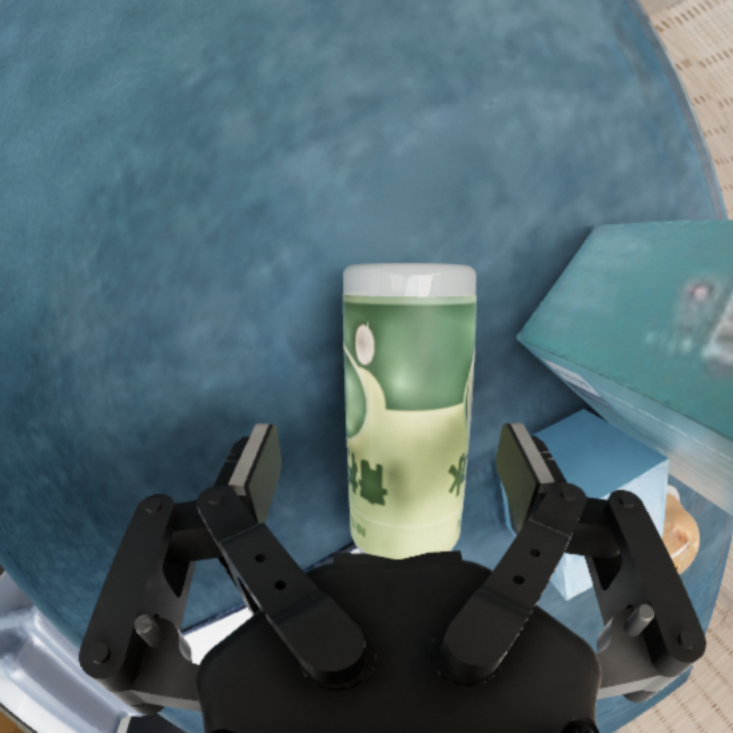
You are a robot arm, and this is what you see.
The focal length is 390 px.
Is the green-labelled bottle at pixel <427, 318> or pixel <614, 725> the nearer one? green-labelled bottle at pixel <427, 318>
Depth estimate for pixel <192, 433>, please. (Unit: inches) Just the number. 8.3
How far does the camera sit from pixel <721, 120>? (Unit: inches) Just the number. 13.3
